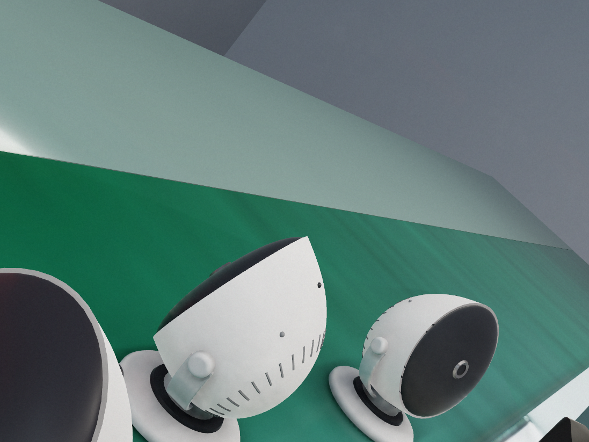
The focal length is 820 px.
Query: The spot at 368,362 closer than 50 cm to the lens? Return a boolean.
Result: false
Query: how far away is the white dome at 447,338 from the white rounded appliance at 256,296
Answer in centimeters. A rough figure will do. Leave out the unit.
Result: 26
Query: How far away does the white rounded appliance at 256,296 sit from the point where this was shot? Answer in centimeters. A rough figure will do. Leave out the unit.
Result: 46
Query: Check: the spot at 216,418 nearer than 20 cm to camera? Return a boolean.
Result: false
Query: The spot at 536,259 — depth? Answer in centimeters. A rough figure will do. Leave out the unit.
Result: 237
